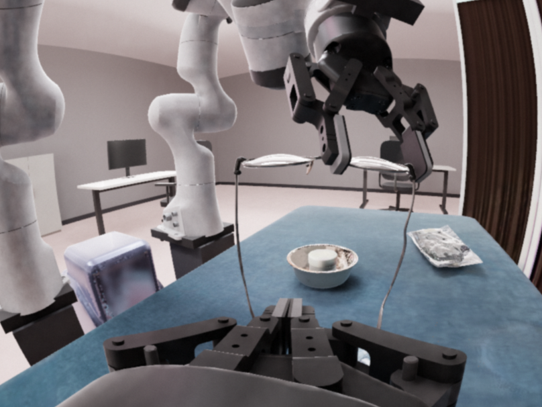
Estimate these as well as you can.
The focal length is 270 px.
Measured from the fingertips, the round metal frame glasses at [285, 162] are 97 mm away.
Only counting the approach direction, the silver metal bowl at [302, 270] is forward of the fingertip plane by 299 mm.
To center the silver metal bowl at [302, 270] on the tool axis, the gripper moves 2 mm left and 25 mm down.
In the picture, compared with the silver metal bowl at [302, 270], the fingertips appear lower.
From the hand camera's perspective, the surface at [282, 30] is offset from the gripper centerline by 289 mm up.
